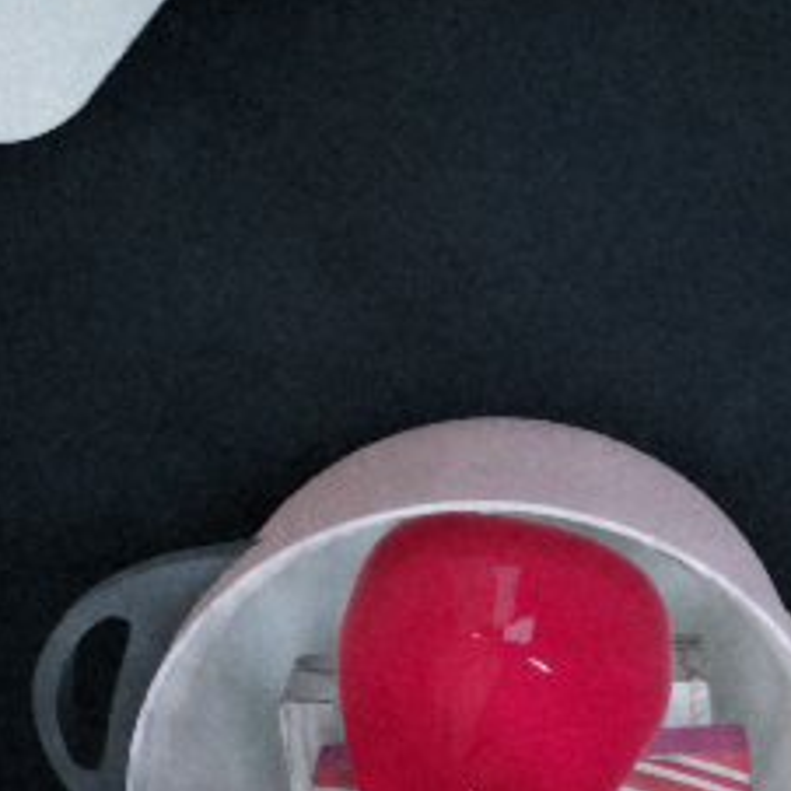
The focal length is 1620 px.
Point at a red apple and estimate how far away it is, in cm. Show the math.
Pixel: (442, 712)
Endpoints: (336, 677), (664, 714)
Size in the image = sqrt((664 - 336)^2 + (714 - 677)^2) = 330 px
Actual size: about 5.0 cm
Depth = focal length * actual size / size in the image = 1620 * 5.0 / 330 = 24.5 cm
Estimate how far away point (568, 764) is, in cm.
23.7
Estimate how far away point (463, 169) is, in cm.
26.5
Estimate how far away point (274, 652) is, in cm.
30.4
